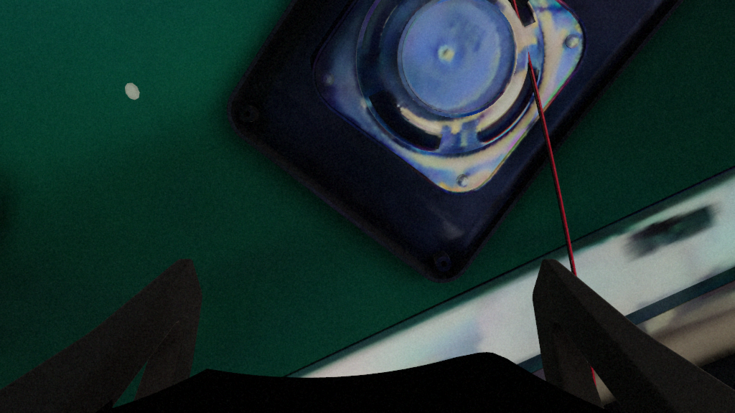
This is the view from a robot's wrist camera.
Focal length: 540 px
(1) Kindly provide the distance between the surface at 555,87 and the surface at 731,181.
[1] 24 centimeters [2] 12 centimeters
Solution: [2]
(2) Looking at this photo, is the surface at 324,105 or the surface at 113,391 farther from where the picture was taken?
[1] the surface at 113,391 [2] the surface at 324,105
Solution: [2]
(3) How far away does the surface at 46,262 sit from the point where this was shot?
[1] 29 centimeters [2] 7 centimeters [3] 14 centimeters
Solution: [1]
